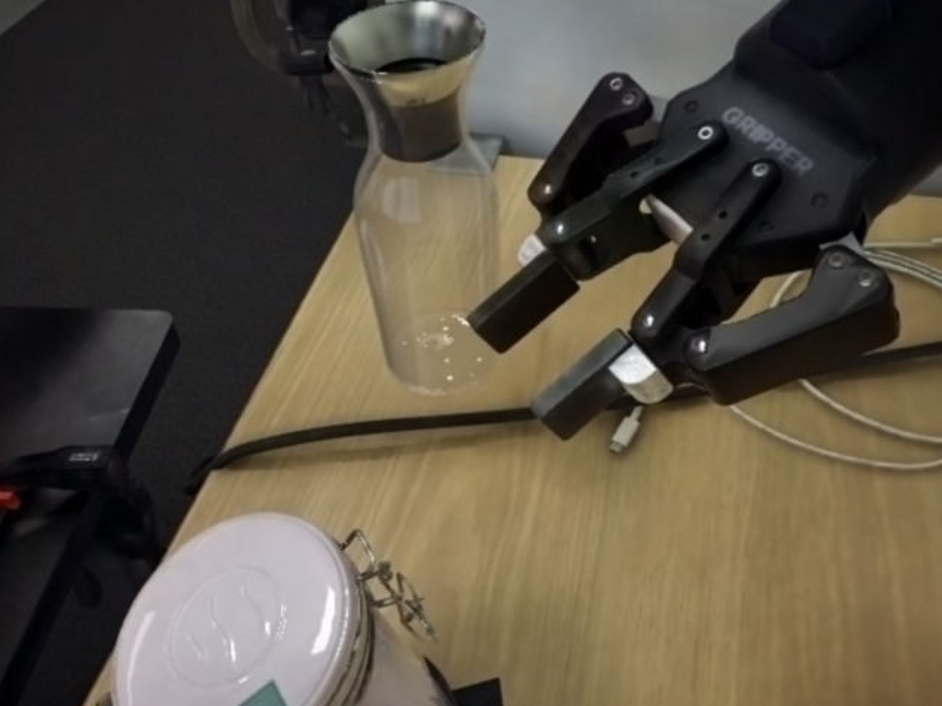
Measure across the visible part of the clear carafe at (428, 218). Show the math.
Real size ≈ 8.6 cm
Edge pixels: (355, 226), (500, 211)
Size in the image = √((500 − 355)² + (226 − 211)²) = 146 px
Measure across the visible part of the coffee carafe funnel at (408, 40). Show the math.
Real size ≈ 8.0 cm
Edge pixels: (329, 40), (482, 40)
Size in the image = 482 − 329 = 153 px
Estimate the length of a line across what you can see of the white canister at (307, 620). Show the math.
Real size ≈ 12.5 cm
Edge pixels: (124, 620), (429, 620)
Size in the image = 429 − 124 = 305 px
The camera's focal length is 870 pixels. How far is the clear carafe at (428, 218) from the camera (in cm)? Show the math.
Depth = focal length × real size ÷ size in the image = 870 × 8.6 ÷ 146 = 51.2 cm
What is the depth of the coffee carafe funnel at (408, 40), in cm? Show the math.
Depth = focal length × real size ÷ size in the image = 870 × 8.0 ÷ 153 = 45.5 cm
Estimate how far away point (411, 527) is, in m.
0.535
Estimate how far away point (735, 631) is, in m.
0.479
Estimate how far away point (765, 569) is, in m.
0.504
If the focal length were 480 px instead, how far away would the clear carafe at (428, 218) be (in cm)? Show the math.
Depth = focal length × real size ÷ size in the image = 480 × 8.6 ÷ 146 = 28.3 cm
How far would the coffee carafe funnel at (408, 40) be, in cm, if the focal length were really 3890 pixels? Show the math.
Depth = focal length × real size ÷ size in the image = 3890 × 8.0 ÷ 153 = 203.4 cm
